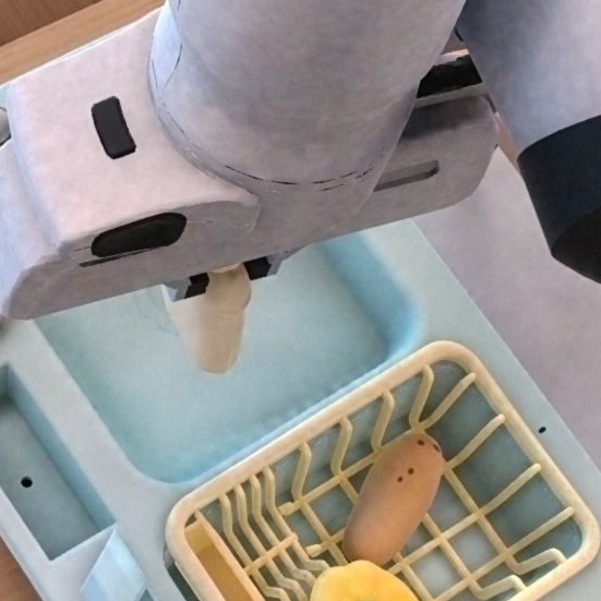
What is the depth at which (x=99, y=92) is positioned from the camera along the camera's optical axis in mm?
494

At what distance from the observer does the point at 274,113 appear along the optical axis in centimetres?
44.1

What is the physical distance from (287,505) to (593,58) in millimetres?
382

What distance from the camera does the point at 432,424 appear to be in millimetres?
799

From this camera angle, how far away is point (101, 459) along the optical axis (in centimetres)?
70.4

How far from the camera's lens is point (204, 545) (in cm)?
72.8

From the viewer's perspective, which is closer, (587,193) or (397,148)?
(587,193)

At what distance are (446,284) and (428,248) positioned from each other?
2.2cm

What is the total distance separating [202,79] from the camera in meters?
0.451

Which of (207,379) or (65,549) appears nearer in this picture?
(65,549)

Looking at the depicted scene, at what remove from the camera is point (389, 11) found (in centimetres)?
39.5

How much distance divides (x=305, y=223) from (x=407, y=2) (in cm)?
12.5

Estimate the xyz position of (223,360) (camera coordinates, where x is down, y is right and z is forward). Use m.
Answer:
(0.027, -0.035, 0.673)

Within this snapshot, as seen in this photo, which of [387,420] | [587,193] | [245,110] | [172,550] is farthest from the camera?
[387,420]

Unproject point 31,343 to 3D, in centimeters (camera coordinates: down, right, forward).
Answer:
(2.0, -13.0, 72.1)

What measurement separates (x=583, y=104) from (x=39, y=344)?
1.228 ft

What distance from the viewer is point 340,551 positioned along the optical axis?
0.765 meters
